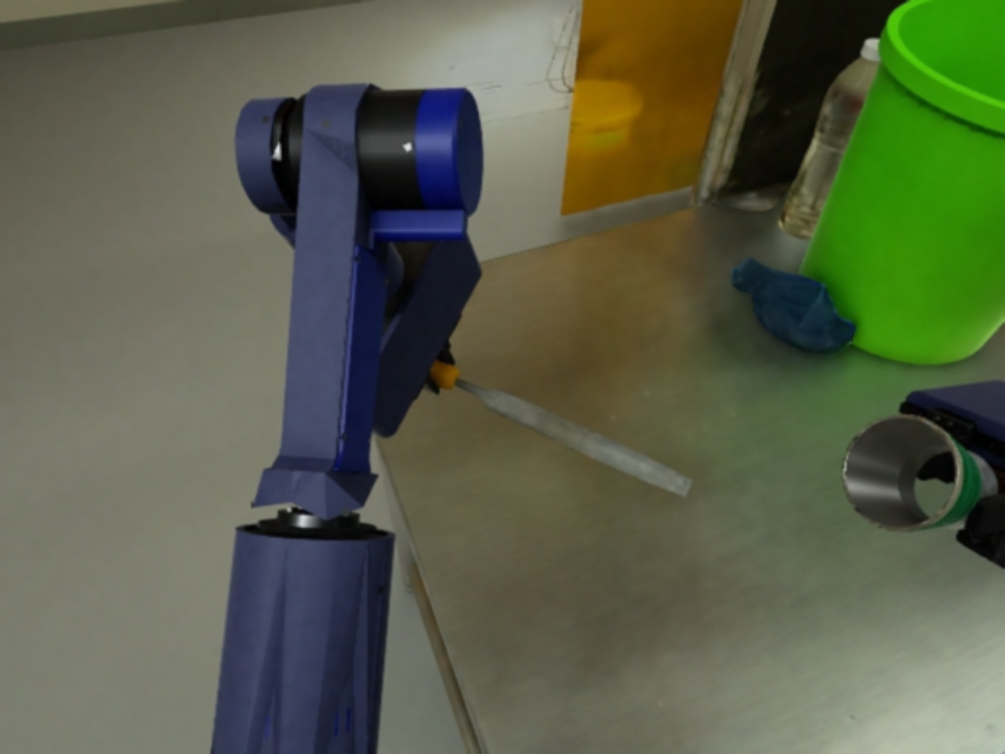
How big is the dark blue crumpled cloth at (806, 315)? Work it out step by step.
True size ≈ 16.0 cm
Opposite edges: (735, 286), (853, 334)
Apparent size = √((853 - 735)² + (334 - 286)²) = 127 px
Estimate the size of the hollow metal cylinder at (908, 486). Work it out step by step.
True size ≈ 5.6 cm
Opposite edges: (879, 527), (949, 433)
Apparent size = √((949 - 879)² + (527 - 433)²) = 117 px
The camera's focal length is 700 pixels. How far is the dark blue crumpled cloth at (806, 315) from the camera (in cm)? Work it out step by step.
Distance = focal length · true size / apparent size = 700 · 16.0 / 127 = 88.2 cm
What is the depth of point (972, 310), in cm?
78.0
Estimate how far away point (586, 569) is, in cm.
67.3
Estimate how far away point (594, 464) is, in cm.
75.1
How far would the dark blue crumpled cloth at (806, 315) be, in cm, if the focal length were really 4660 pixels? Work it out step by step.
Distance = focal length · true size / apparent size = 4660 · 16.0 / 127 = 587.1 cm
